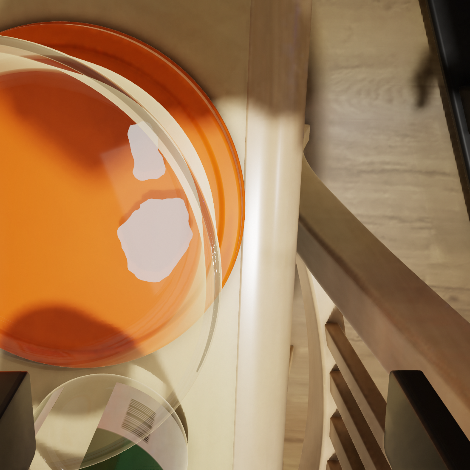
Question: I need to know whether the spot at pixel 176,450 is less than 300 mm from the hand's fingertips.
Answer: yes

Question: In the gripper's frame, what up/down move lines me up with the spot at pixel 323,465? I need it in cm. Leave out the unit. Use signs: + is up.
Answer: -28.6

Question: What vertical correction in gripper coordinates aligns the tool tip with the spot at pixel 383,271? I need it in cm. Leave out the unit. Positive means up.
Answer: -3.8

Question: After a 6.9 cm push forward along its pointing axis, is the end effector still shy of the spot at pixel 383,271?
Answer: yes

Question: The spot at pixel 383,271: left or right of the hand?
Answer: right

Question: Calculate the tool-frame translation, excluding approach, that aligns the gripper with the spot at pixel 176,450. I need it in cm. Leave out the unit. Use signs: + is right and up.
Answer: [-1.4, -9.2]

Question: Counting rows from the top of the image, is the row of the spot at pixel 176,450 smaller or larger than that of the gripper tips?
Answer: larger

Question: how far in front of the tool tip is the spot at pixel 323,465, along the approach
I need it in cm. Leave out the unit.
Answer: 32.4

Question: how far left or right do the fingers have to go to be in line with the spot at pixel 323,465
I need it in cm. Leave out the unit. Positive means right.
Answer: 10.7

